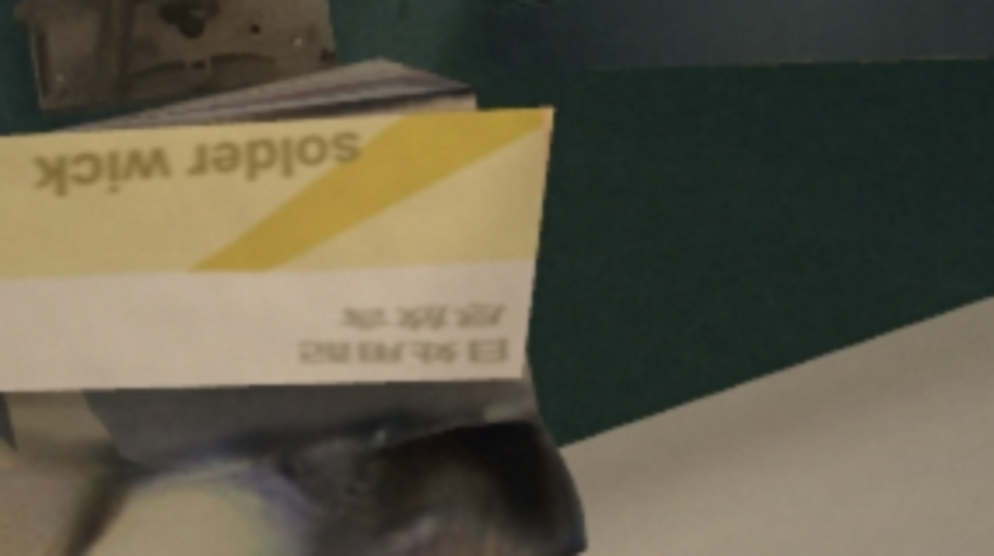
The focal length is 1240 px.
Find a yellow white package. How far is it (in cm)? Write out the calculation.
Location: (131, 211)
Edge pixels: (216, 126), (230, 384)
Size in the image = √((230 − 216)² + (384 − 126)²) = 258 px
True size ≈ 8.5 cm
Depth = focal length × true size ÷ size in the image = 1240 × 8.5 ÷ 258 = 40.9 cm
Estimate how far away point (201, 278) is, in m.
0.391
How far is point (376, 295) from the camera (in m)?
0.417
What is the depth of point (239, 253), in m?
0.400
